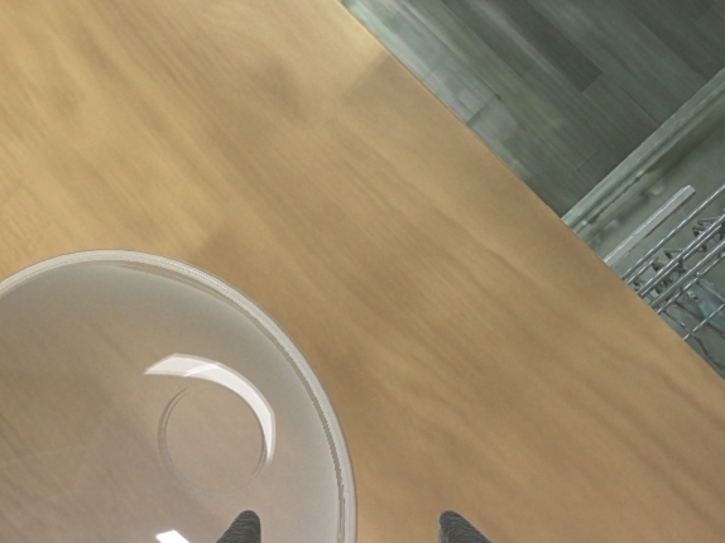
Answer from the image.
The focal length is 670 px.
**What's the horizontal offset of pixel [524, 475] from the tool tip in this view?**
2.8 in right

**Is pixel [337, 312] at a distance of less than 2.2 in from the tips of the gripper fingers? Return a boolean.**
false

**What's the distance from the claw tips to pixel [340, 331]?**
4.7 in

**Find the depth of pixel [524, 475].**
10.7 in

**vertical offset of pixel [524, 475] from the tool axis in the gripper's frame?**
0.5 in down

